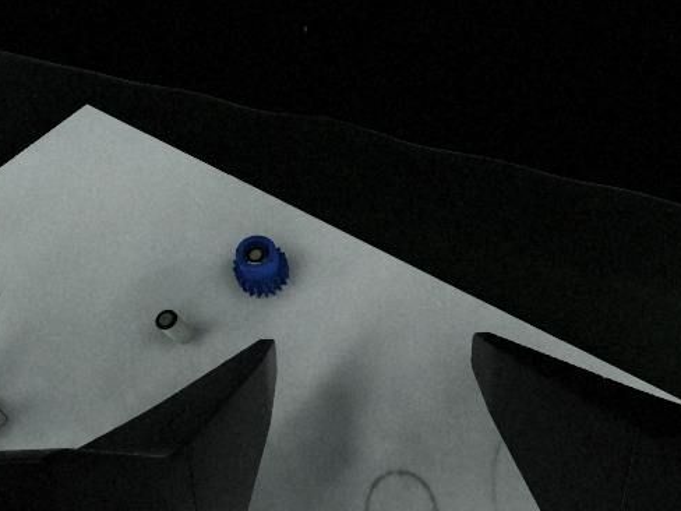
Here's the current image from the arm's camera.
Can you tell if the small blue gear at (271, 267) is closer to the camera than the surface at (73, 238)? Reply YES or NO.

YES

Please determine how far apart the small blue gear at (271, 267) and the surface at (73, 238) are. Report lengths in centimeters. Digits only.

10.1

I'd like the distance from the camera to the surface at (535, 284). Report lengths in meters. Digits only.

0.174

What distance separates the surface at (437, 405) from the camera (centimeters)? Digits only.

14.3

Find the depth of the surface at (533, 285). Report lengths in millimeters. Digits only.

174

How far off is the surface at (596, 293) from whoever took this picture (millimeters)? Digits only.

171

